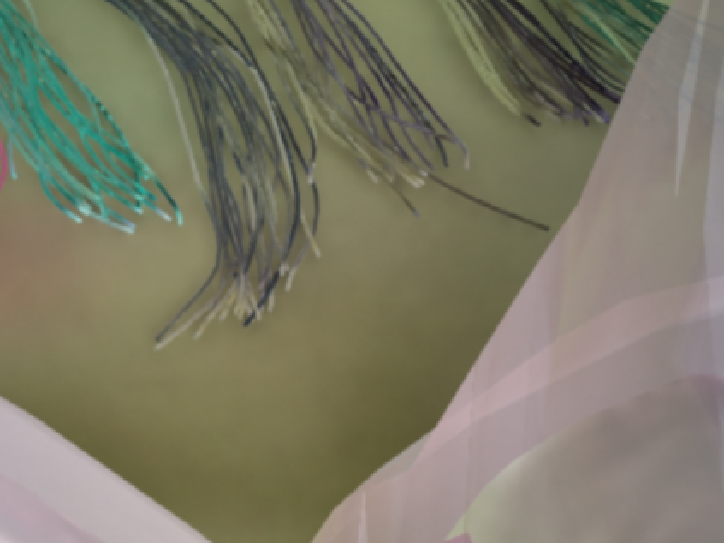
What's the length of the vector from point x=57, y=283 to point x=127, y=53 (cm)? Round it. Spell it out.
sixteen centimetres
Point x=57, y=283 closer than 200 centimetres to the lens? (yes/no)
yes
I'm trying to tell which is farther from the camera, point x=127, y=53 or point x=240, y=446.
point x=127, y=53
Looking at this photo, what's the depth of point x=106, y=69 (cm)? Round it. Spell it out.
one hundred fifteen centimetres
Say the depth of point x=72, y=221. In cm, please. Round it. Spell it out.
one hundred five centimetres
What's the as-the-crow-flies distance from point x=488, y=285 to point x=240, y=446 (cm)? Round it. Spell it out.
twelve centimetres
